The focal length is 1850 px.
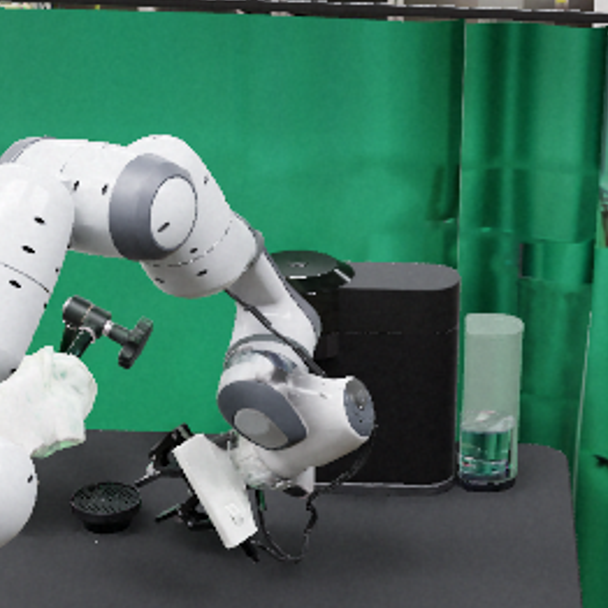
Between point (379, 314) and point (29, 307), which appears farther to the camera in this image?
point (379, 314)

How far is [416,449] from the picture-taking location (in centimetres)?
243.9

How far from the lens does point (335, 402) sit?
2.10 m

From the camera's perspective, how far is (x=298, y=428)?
82.82 inches

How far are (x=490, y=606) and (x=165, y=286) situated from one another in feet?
1.91

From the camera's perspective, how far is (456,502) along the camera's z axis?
2449 mm

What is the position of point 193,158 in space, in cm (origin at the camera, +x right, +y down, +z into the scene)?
(-11.2, -14.7, 189.1)

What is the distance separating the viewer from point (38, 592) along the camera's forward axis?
2241mm

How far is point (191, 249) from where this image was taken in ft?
6.27

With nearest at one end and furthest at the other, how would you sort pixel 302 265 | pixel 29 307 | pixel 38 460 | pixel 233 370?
1. pixel 29 307
2. pixel 233 370
3. pixel 302 265
4. pixel 38 460

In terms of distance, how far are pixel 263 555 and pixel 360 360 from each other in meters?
0.28

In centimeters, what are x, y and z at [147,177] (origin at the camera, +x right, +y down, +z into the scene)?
(-14.7, -11.9, 175.2)

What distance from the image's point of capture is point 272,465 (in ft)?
7.11

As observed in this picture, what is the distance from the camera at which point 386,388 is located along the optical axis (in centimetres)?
241.0

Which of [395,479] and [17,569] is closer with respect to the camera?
[17,569]

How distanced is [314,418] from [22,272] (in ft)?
1.69

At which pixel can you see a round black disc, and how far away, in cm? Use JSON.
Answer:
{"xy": [112, 507], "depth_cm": 237.0}

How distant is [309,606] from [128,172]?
68.1cm

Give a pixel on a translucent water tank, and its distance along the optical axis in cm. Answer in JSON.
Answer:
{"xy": [483, 374], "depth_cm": 240.8}
